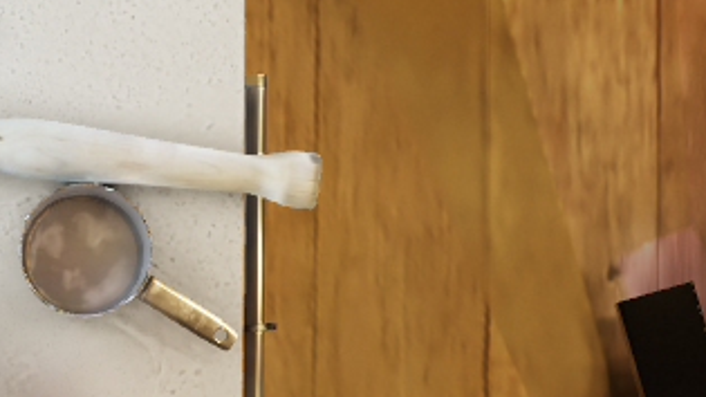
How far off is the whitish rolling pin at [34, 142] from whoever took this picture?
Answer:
4.40 m.
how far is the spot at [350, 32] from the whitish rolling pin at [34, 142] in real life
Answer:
1.01 m.
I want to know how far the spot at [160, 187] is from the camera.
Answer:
4.45 m.
